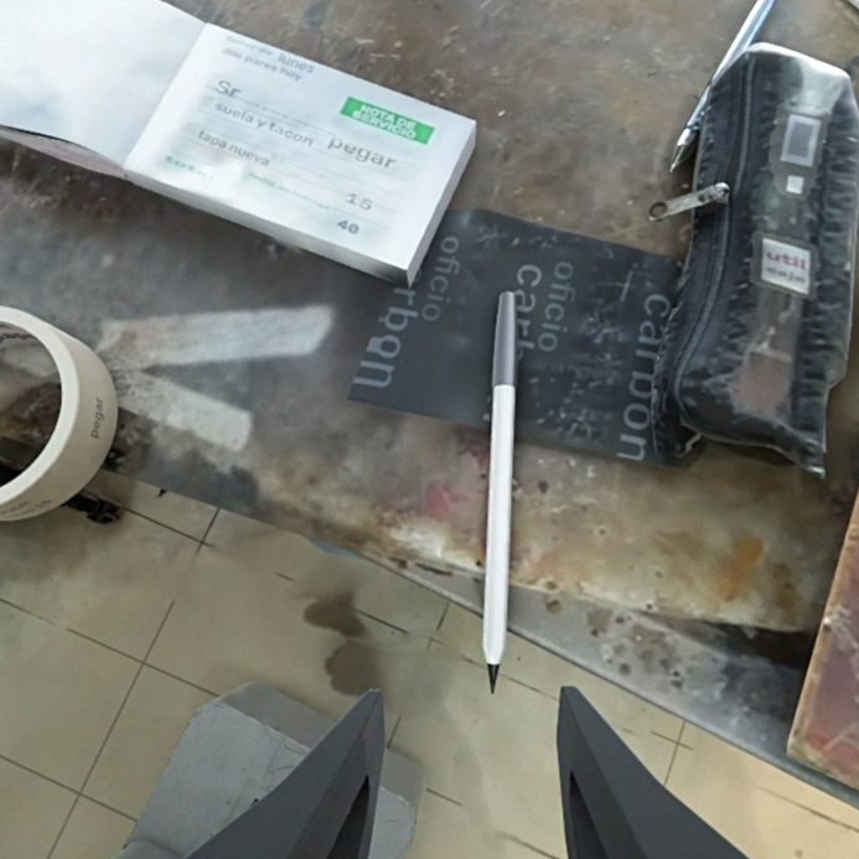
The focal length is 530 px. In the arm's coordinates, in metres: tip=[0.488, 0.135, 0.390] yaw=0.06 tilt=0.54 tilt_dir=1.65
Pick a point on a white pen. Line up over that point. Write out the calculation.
White pen: at (501, 511)
Spot straight below the gripper: (478, 597)
Error right in the image ≈ 0.010 m
Error up in the image ≈ 0.053 m
Image right, in the arm's axes = (cos(yaw), sin(yaw)) = (cos(0.06), sin(0.06)) = (0.998, 0.060)
Image up, in the arm's axes = (-sin(yaw), cos(yaw)) = (-0.060, 0.998)
Move = error right × image right + error up × image up = 0.010 × (0.998, 0.060) + 0.053 × (-0.060, 0.998) = (0.007, 0.053) m
Target = tip + move = (0.488, 0.135) + (0.007, 0.053) = (0.495, 0.188) m
Length of the move = √(0.007² + 0.053²) = 0.053 m
Lined up before moving (within 0.02 m)? 0.053 ≥ 0.02, so no
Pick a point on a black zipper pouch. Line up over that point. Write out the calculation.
Black zipper pouch: at (772, 334)
Spot straight below the gripper: (478, 597)
Error right in the image ≈ 0.125 m
Error up in the image ≈ 0.131 m
Image right, in the arm's axes = (cos(yaw), sin(yaw)) = (cos(0.06), sin(0.06)) = (0.998, 0.060)
Image up, in the arm's axes = (-sin(yaw), cos(yaw)) = (-0.060, 0.998)
Move = error right × image right + error up × image up = 0.125 × (0.998, 0.060) + 0.131 × (-0.060, 0.998) = (0.117, 0.138) m
Target = tip + move = (0.488, 0.135) + (0.117, 0.138) = (0.605, 0.273) m
Length of the move = √(0.117² + 0.138²) = 0.181 m
Lined up before moving (within 0.02 m)? 0.181 ≥ 0.02, so no
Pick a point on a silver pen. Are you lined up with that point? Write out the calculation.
Silver pen: at (762, 1)
Spot straight below the gripper: (478, 597)
Error right in the image ≈ 0.146 m
Error up in the image ≈ 0.332 m
Image right, in the arm's axes = (cos(yaw), sin(yaw)) = (cos(0.06), sin(0.06)) = (0.998, 0.060)
Image up, in the arm's axes = (-sin(yaw), cos(yaw)) = (-0.060, 0.998)
Move = error right × image right + error up × image up = 0.146 × (0.998, 0.060) + 0.332 × (-0.060, 0.998) = (0.126, 0.340) m
Target = tip + move = (0.488, 0.135) + (0.126, 0.340) = (0.614, 0.475) m
Length of the move = √(0.126² + 0.340²) = 0.363 m
Lined up (within 0.02 m)? 0.363 ≥ 0.02, so no
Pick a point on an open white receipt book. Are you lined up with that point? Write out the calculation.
Open white receipt book: at (343, 206)
Spot straight below the gripper: (478, 597)
Error right in the image ≈ -0.070 m
Error up in the image ≈ 0.202 m
Image right, in the arm's axes = (cos(yaw), sin(yaw)) = (cos(0.06), sin(0.06)) = (0.998, 0.060)
Image up, in the arm's axes = (-sin(yaw), cos(yaw)) = (-0.060, 0.998)
Move = error right × image right + error up × image up = -0.070 × (0.998, 0.060) + 0.202 × (-0.060, 0.998) = (-0.082, 0.197) m
Target = tip + move = (0.488, 0.135) + (-0.082, 0.197) = (0.406, 0.332) m
Length of the move = √((-0.082)² + 0.197²) = 0.213 m
Lined up (within 0.02 m)? 0.213 ≥ 0.02, so no
